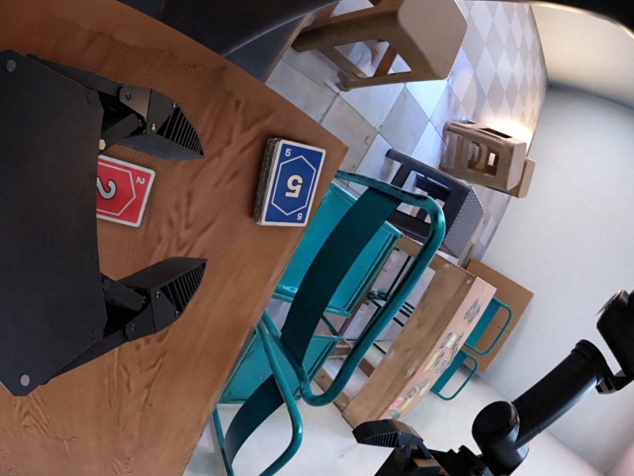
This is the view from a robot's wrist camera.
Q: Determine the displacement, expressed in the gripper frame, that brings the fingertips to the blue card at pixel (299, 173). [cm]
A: Right: 5.7 cm / up: 3.2 cm / forward: 10.4 cm.
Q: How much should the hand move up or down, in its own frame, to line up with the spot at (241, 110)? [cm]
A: Up: 9.0 cm.
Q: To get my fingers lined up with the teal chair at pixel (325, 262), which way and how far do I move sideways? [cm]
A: Right: 7.2 cm.
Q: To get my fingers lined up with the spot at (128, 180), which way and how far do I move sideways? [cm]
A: Left: 7.9 cm.
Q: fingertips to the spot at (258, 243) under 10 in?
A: Yes.
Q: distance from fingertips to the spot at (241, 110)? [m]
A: 0.113 m.
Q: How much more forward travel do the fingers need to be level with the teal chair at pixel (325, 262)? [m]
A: 0.306 m.
